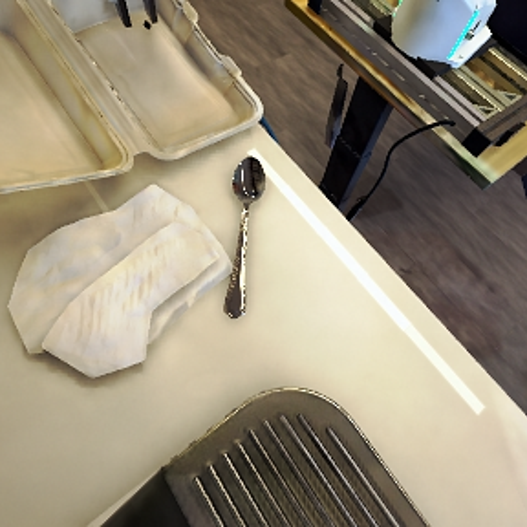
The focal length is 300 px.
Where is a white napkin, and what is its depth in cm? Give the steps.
Pixel: (112, 257)
Endpoints: (67, 225), (157, 339)
Apparent size = √((157 - 67)² + (339 - 225)²) = 145 px
Physical size ≈ 13.5 cm
Depth = focal length × physical size / apparent size = 300 × 13.5 / 145 = 27.9 cm
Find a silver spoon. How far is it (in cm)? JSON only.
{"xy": [251, 178], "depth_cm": 32.5}
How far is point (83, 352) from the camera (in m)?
0.228
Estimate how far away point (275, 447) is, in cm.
19.9
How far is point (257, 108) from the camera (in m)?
0.350
